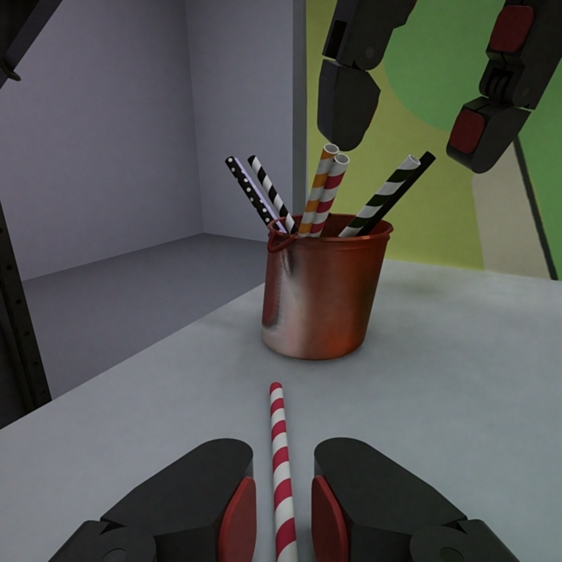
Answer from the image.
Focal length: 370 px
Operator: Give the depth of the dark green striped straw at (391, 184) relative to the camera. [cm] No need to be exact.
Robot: Measured from the camera, the dark green striped straw at (391, 184) is 24 cm away.
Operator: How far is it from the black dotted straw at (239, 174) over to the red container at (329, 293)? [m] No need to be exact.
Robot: A straight line from the black dotted straw at (239, 174) to the red container at (329, 293) would be 0.14 m long.
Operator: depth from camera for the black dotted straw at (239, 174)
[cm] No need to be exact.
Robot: The distance from the camera to the black dotted straw at (239, 174) is 33 cm.
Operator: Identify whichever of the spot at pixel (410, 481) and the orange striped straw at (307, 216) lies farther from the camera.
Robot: Of the spot at pixel (410, 481) and the orange striped straw at (307, 216), the one farther from the camera is the orange striped straw at (307, 216).
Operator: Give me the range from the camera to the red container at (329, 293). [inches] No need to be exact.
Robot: Relative to the camera, the red container at (329, 293) sits at a depth of 11 in.
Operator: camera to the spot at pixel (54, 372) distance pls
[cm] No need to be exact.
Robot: The distance from the camera to the spot at pixel (54, 372) is 159 cm.
